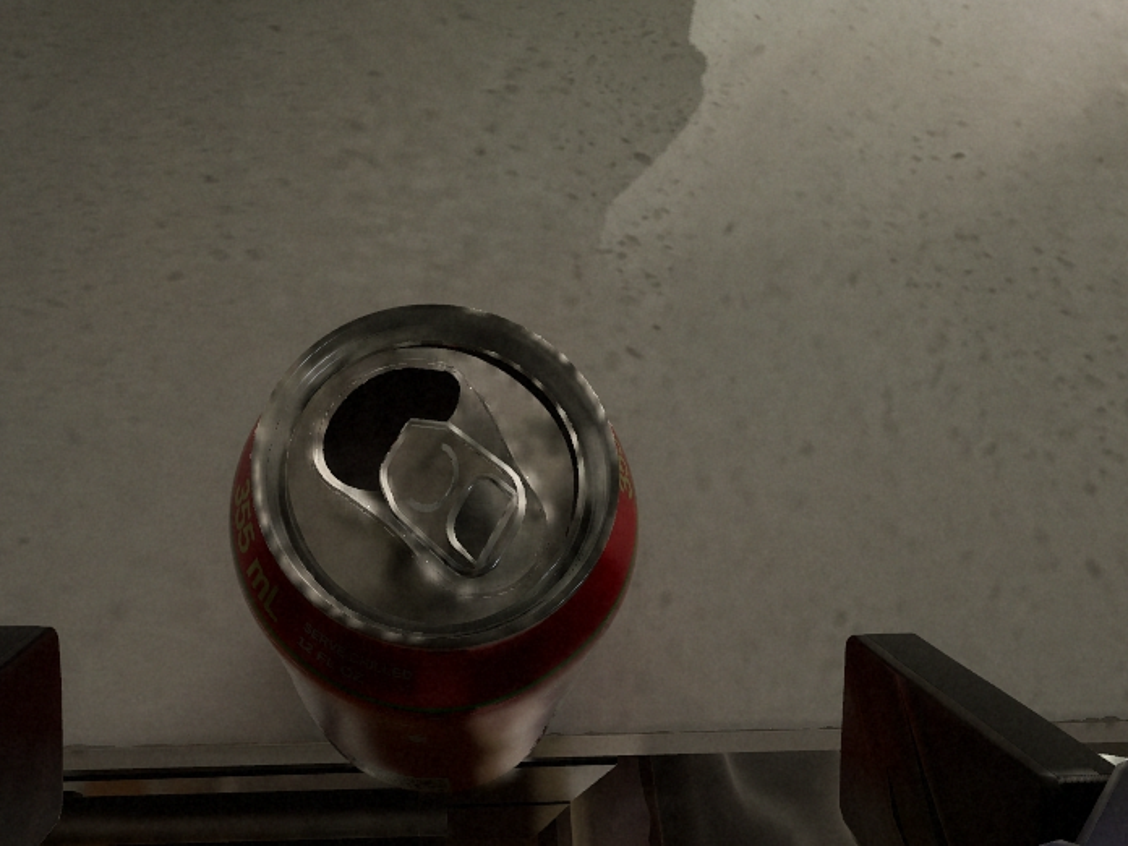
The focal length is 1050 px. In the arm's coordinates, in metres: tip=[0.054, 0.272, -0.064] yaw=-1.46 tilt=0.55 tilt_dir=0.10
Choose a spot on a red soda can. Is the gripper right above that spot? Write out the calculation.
Red soda can: at (378, 579)
Going straight down, the gripper lands at: (445, 712)
Offset right in the picture ≈ -0.010 m
Offset up in the picture ≈ 0.016 m
Picture right, in the arm's axes = (cos(yaw), sin(yaw)) = (cos(-1.46), sin(-1.46)) = (0.111, -0.994)
Picture up, in the arm's axes = (-sin(yaw), cos(yaw)) = (0.994, 0.111)
Move = offset right · picture right + offset up · picture up = -0.010 · (0.111, -0.994) + 0.016 · (0.994, 0.111) = (0.015, 0.012) m
Target = tip + move = (0.054, 0.272) + (0.015, 0.012) = (0.069, 0.284) m
Distance to move = √(0.015² + 0.012²) = 0.019 m
Lined up (within 0.02 m)? 0.019 < 0.02, so yes
